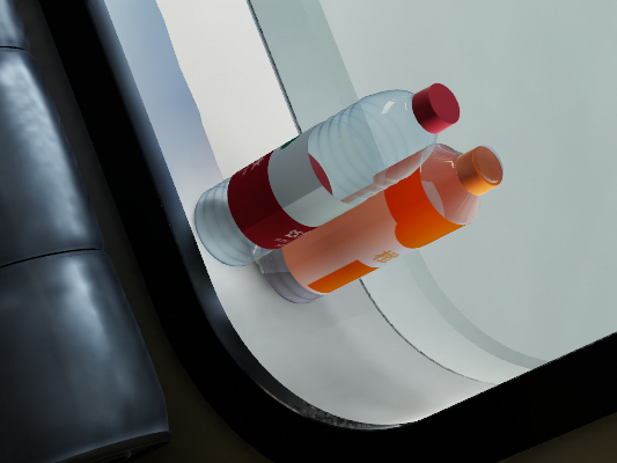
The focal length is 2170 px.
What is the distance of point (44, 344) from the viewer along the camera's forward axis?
149.0 centimetres

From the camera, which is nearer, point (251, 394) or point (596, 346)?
point (596, 346)

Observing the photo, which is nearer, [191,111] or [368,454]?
[368,454]

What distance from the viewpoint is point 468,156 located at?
1.472m

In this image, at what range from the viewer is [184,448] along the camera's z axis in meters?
1.567

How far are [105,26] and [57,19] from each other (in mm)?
41

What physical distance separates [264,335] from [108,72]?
0.221 metres

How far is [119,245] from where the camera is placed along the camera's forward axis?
1.585 m

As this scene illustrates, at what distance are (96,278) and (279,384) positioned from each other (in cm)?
15.3

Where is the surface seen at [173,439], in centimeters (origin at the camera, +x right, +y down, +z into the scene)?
(-9.8, 15.0, 156.0)

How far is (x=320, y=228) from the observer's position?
1.542 metres

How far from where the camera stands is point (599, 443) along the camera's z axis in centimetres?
133.5

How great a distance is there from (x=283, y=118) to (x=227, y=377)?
0.811ft

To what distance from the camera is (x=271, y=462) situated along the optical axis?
59.60 inches

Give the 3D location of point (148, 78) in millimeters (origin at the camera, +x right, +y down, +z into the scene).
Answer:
(-117, -112, 1588)

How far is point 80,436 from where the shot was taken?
148.4cm

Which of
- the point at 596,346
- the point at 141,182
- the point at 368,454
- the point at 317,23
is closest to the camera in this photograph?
the point at 596,346
